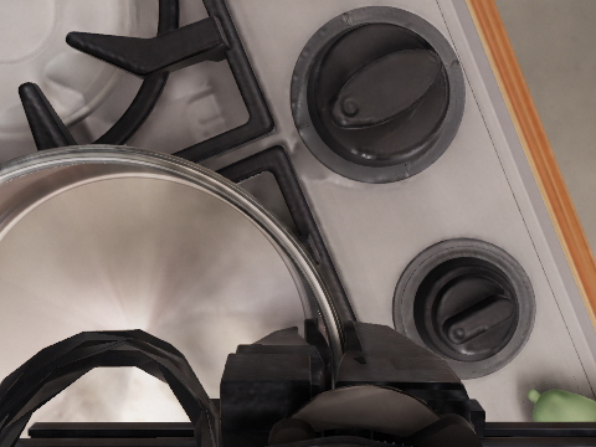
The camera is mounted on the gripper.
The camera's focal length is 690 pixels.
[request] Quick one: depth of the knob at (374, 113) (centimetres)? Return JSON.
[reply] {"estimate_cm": 21.2}
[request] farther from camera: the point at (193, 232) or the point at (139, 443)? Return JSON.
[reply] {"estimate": "point at (193, 232)"}
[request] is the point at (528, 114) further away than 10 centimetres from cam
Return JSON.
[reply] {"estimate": true}
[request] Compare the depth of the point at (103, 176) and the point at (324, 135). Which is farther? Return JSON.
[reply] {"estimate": "point at (324, 135)"}
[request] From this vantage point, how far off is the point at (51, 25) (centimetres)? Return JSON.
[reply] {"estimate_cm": 22.2}
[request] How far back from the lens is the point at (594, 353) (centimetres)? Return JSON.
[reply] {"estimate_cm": 24.2}
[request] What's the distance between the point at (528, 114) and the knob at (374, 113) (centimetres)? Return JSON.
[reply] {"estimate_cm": 6.8}
